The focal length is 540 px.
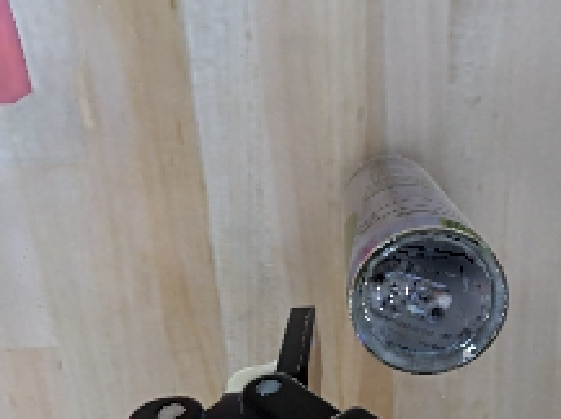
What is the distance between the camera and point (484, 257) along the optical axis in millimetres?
166

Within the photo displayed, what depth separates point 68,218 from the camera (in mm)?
319

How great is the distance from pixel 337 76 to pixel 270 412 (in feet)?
0.70

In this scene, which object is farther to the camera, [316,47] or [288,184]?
[288,184]

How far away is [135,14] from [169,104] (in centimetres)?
4.7

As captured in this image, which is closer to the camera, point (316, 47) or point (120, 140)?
point (316, 47)

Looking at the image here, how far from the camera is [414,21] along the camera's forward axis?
0.894ft

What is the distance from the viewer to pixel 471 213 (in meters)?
0.29

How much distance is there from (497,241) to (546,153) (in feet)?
0.18

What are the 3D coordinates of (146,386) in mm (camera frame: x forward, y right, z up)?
(343, -80, -110)

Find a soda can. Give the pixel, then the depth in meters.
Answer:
[451,296], 0.168 meters

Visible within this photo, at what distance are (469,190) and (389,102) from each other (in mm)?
67

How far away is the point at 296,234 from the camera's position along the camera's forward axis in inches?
12.14

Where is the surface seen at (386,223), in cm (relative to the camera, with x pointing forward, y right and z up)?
(17.6, 3.6, -0.5)

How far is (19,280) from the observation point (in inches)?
13.06

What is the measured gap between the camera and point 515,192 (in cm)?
29.0

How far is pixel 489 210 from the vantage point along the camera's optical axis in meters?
0.29
